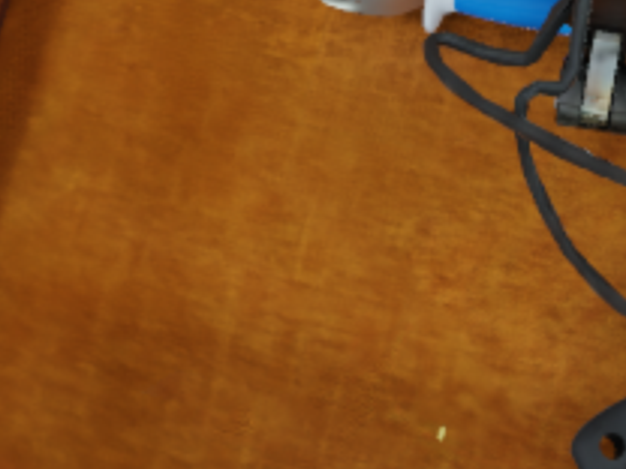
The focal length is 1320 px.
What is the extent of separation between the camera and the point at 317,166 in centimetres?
56.6

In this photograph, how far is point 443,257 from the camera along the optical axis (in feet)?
1.81

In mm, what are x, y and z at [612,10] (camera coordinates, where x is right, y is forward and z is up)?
(95, 410, 71)

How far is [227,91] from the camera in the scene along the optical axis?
0.58m

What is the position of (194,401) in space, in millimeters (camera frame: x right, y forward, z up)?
(-48, 559, -68)

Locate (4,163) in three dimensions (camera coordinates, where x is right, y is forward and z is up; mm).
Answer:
(-136, 603, 32)

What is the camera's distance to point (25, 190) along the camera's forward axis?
595mm

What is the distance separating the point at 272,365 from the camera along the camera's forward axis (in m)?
0.56

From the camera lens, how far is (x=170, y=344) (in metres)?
0.56

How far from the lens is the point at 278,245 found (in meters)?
0.56

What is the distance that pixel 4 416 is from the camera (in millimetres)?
577

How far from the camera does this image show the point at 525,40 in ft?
1.84

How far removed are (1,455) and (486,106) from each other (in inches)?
11.95
